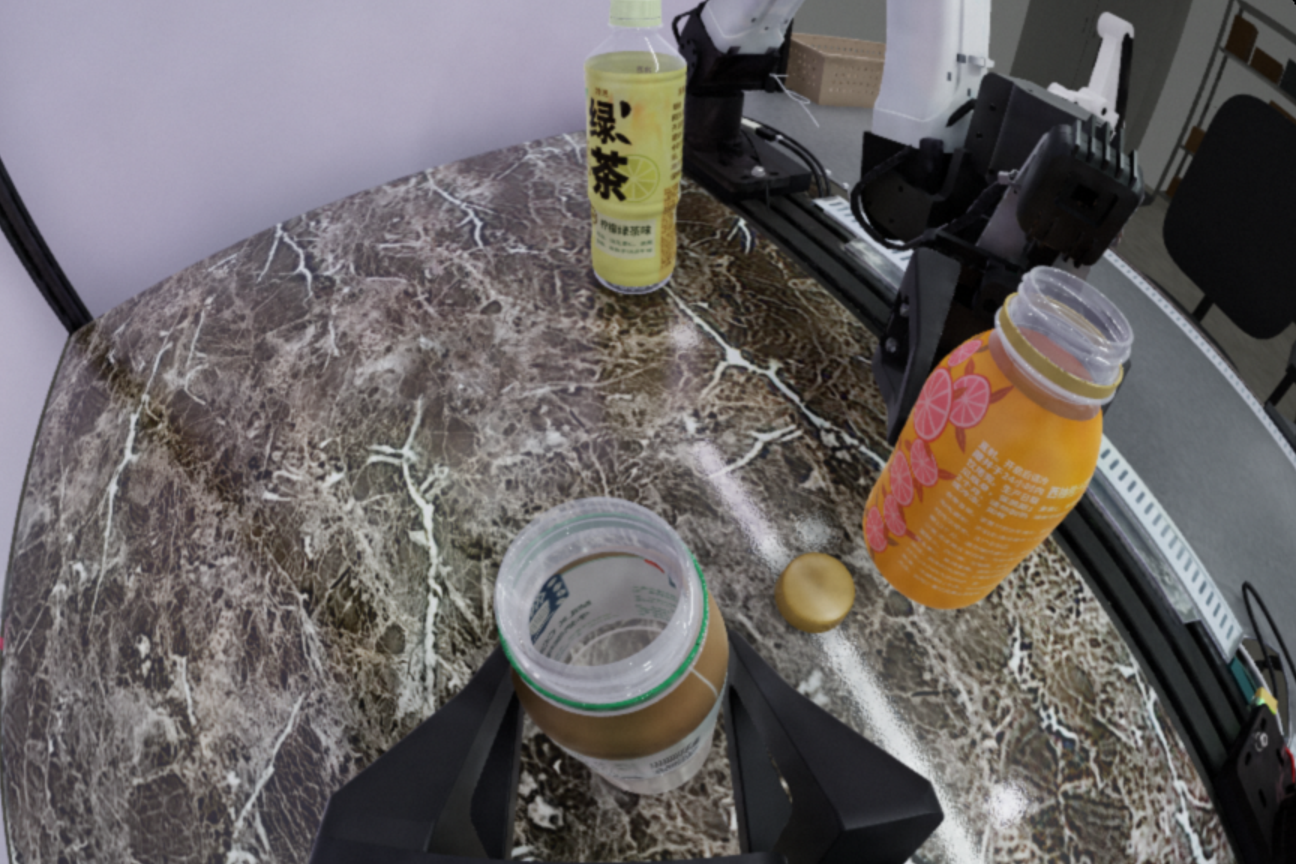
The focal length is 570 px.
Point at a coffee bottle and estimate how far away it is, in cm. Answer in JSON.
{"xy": [660, 651], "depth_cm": 9.1}
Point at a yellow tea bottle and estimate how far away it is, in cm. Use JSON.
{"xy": [644, 206], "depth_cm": 33.9}
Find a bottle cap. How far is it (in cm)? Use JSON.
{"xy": [813, 588], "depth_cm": 26.2}
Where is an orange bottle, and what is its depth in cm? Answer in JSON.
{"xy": [1044, 357], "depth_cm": 11.1}
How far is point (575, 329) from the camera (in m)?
0.386
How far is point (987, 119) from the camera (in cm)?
21.1
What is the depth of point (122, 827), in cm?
18.8
